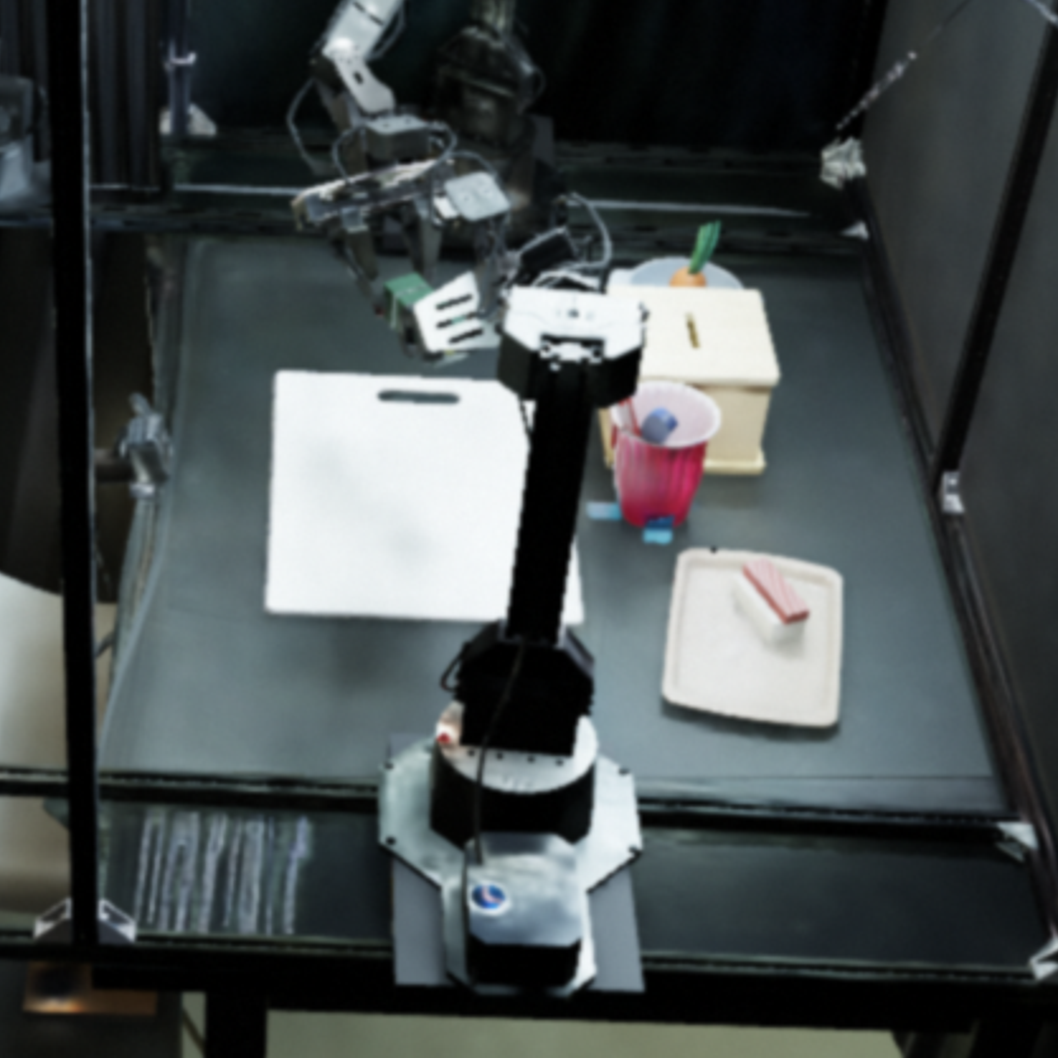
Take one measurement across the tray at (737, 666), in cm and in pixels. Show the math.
Real size ~ 15.2 cm
Edges: (667, 626), (842, 646)
Size in the image = sqrt((842 - 667)**2 + (646 - 626)**2) = 176 px
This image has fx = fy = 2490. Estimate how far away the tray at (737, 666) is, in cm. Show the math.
Depth = focal length * real size / size in the image = 2490 * 15.2 / 176 = 215.0 cm
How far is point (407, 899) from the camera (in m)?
1.90
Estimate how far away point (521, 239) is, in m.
2.60
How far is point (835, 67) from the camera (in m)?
2.72
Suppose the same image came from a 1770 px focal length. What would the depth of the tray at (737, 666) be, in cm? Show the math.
Depth = focal length * real size / size in the image = 1770 * 15.2 / 176 = 152.9 cm
